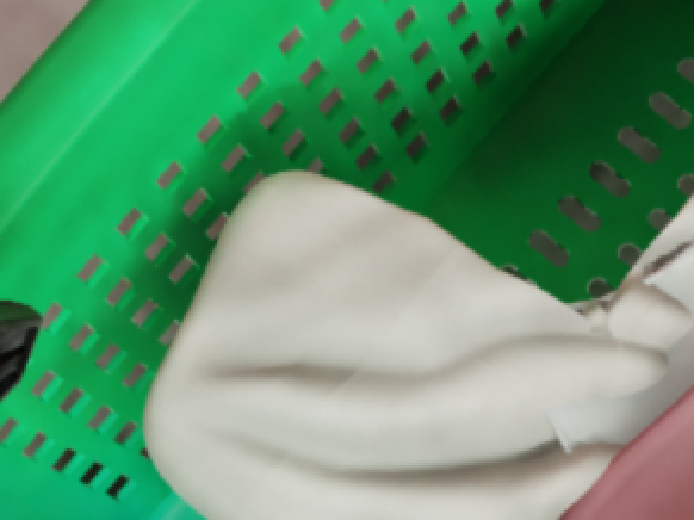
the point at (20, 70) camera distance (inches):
35.1
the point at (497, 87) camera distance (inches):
34.3
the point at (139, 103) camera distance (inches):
31.0
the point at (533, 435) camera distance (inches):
30.3
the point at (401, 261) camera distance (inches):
30.3
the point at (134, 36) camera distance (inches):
30.8
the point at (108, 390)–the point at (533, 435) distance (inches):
3.7
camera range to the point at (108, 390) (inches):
32.6
